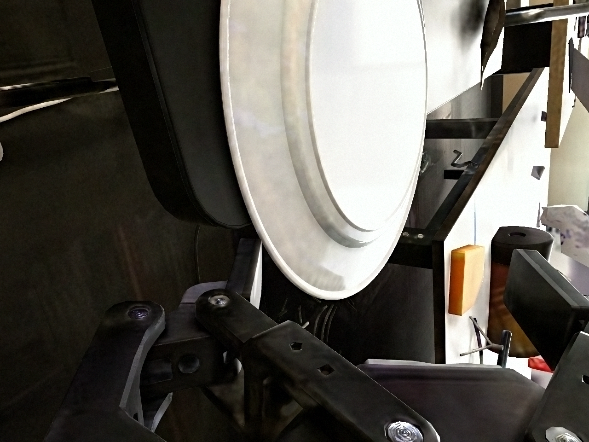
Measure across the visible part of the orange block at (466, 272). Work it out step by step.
Actual size ≈ 15.7 cm
Edges: (465, 312), (468, 244)
Apparent size = √((468 − 465)² + (312 − 244)²) = 68 px
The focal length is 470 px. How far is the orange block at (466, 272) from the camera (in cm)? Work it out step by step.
Depth = focal length × actual size ÷ apparent size = 470 × 15.7 ÷ 68 = 108.5 cm
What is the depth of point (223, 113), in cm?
13.9
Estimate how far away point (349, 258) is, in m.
0.21
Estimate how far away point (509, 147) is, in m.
1.53
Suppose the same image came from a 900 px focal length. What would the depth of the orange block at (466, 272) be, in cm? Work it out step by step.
Depth = focal length × actual size ÷ apparent size = 900 × 15.7 ÷ 68 = 207.8 cm
